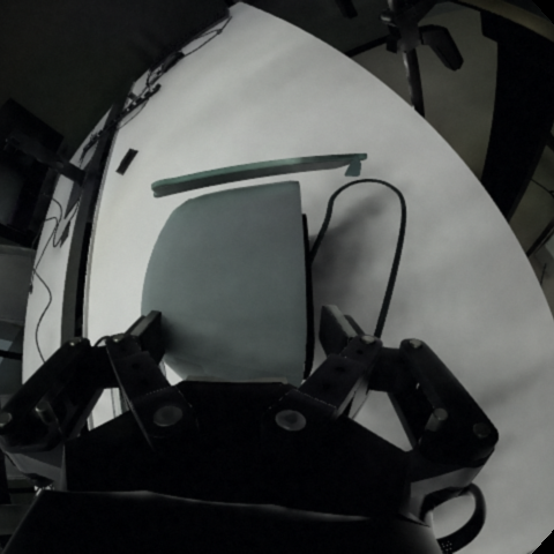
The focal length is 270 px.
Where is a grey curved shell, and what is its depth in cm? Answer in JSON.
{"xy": [252, 264], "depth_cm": 14.2}
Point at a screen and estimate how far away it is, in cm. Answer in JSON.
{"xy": [19, 165], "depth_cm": 60.2}
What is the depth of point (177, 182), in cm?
16.3
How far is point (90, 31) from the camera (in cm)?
90.8
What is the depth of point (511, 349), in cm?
14.1
